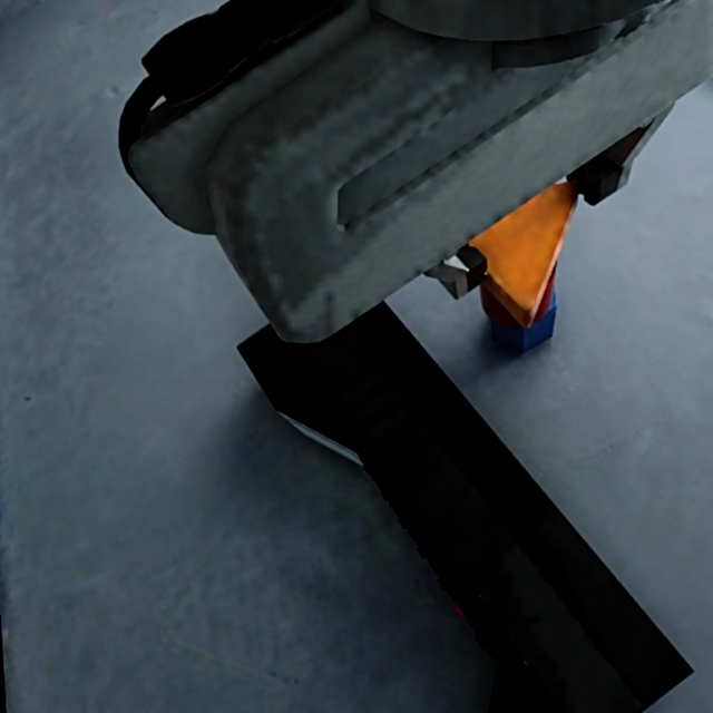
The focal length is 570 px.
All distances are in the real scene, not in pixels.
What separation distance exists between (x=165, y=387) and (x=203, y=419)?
0.033 m

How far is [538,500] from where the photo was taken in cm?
21.3

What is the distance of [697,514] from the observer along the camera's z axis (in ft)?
0.772

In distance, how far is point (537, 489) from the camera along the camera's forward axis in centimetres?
21.5

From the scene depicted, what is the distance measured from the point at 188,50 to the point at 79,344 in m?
0.289

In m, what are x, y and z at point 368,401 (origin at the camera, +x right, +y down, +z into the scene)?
(0.005, 0.019, 0.245)

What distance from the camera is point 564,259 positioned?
0.295m

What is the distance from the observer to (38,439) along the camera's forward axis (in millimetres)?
330

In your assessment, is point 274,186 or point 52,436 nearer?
point 274,186

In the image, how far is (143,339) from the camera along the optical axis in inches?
13.39

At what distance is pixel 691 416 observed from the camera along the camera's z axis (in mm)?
251

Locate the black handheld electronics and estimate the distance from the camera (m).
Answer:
(451, 470), 0.225 m

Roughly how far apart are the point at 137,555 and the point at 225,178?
23.4 centimetres

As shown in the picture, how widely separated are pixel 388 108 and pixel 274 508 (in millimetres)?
210

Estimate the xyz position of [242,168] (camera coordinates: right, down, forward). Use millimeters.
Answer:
(-23, -37, 113)

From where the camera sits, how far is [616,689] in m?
0.185

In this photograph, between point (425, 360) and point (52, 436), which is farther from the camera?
point (52, 436)

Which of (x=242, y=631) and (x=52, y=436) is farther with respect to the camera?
(x=52, y=436)
